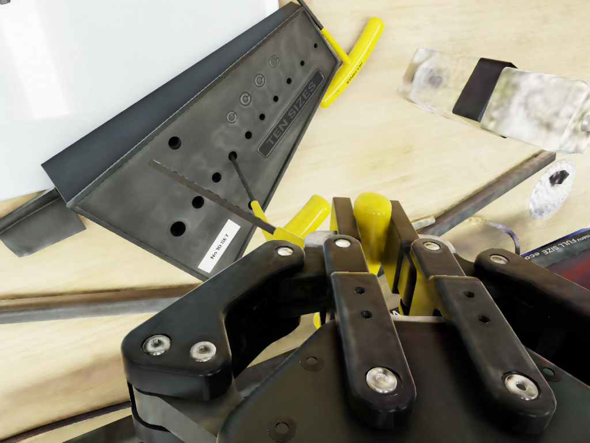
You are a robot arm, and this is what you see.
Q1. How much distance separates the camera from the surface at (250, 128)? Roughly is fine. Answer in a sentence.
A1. The distance between the lens and the surface at (250, 128) is 0.29 m.

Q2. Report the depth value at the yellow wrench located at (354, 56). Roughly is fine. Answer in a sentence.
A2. The range from the camera to the yellow wrench located at (354, 56) is 0.32 m.

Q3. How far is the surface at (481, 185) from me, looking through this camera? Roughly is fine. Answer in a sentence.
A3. The distance from the camera to the surface at (481, 185) is 0.50 m.

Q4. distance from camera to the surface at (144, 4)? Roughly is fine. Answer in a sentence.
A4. From the lens, the surface at (144, 4) is about 0.25 m away.

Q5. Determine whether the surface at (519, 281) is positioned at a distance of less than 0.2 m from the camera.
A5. Yes

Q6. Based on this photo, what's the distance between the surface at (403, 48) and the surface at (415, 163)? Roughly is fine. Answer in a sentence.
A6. A string stretched from the surface at (403, 48) to the surface at (415, 163) would measure 0.12 m.

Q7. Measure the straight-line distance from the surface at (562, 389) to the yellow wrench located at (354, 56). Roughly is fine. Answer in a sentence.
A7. The distance separating the surface at (562, 389) and the yellow wrench located at (354, 56) is roughly 0.29 m.

